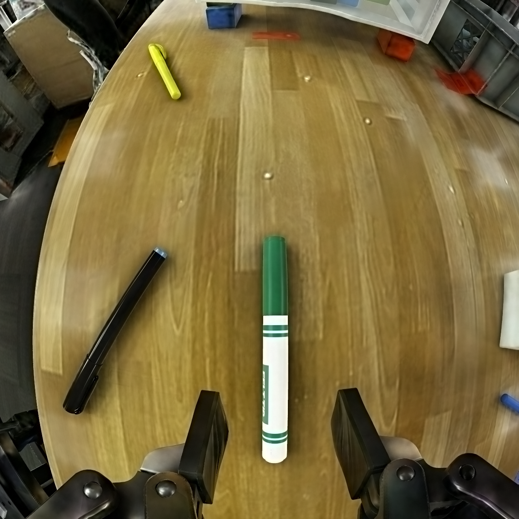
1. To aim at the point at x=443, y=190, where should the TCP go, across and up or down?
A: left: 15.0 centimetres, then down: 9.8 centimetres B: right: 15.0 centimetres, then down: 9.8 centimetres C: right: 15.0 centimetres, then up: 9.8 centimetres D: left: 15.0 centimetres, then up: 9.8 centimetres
C: right: 15.0 centimetres, then up: 9.8 centimetres
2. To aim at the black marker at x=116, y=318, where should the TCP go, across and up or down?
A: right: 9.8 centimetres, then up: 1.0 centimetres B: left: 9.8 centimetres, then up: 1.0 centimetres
B: left: 9.8 centimetres, then up: 1.0 centimetres
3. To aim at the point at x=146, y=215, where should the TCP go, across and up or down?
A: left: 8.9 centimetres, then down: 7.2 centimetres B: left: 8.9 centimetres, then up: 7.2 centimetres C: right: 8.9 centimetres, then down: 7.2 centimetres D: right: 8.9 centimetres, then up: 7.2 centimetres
B: left: 8.9 centimetres, then up: 7.2 centimetres
